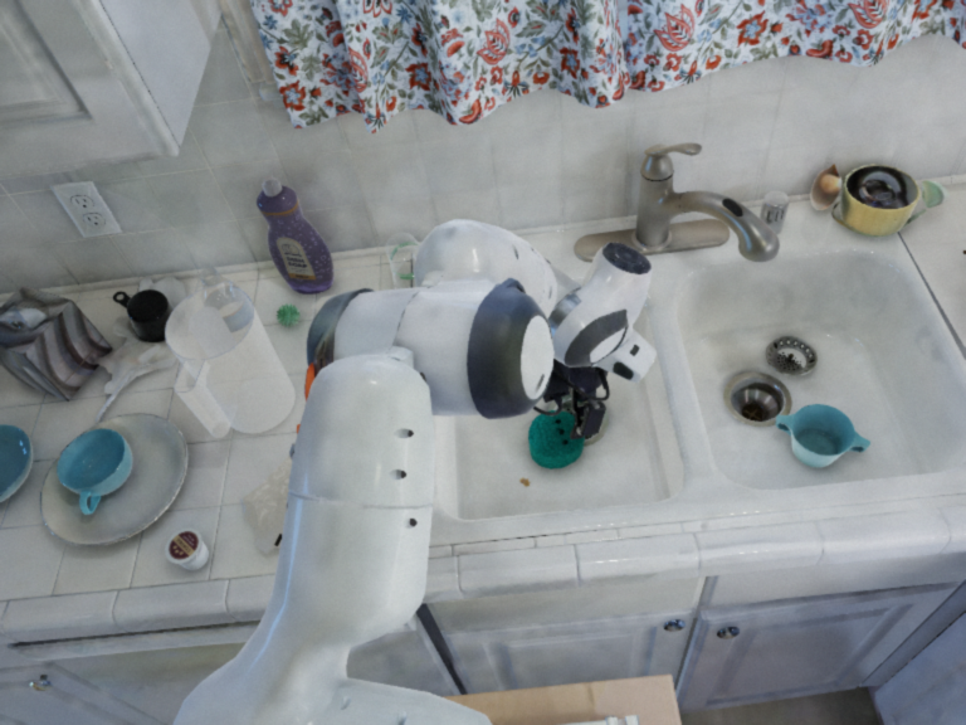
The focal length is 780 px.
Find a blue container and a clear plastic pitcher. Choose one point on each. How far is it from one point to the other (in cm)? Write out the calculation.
Blue container: pixel (828, 434), depth ≈ 130.4 cm
Clear plastic pitcher: pixel (238, 397), depth ≈ 111.8 cm
Difference across the image ≈ 92.7 cm
Depth difference = 130.4 - 111.8 = 18.6 cm
Distance = sqrt(difference across the image^2 + depth difference^2) = sqrt(92.7^2 + 18.6^2) = 94.5 cm
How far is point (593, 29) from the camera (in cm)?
97.7
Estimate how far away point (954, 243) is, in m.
1.266
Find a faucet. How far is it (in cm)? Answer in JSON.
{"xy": [653, 202], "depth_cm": 123.5}
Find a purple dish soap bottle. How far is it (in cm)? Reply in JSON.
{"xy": [292, 249], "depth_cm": 128.3}
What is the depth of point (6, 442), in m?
1.225
